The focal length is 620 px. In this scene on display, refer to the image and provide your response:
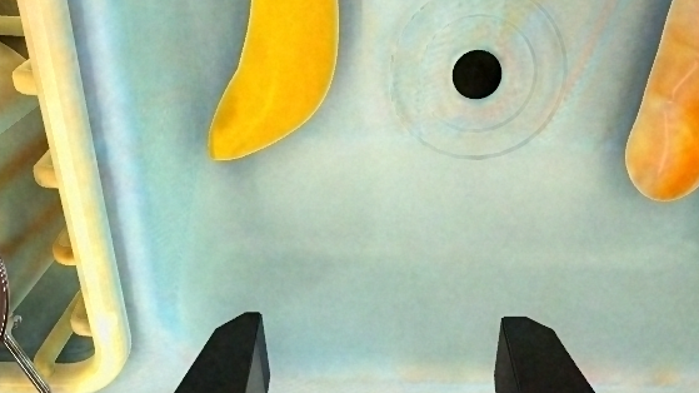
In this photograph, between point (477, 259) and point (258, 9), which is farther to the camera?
point (477, 259)

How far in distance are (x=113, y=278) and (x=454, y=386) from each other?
11.1 cm

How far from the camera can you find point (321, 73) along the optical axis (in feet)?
0.616

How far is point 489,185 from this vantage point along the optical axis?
0.766ft

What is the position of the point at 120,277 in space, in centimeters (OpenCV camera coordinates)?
(-6.6, 2.3, 18.5)

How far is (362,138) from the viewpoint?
22.5 cm

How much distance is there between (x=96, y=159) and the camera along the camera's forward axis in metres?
0.167

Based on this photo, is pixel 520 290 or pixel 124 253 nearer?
pixel 124 253

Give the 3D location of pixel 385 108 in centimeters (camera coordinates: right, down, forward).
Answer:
(1.3, -3.1, 22.0)

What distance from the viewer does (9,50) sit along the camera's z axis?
19.1 centimetres

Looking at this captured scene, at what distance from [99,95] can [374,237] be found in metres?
0.120

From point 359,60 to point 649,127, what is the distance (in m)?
0.098

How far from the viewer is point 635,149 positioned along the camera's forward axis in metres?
0.204

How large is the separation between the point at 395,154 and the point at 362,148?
0.013m

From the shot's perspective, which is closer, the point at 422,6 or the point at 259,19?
the point at 259,19

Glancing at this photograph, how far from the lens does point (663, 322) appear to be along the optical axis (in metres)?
0.220

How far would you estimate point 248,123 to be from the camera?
0.632 ft
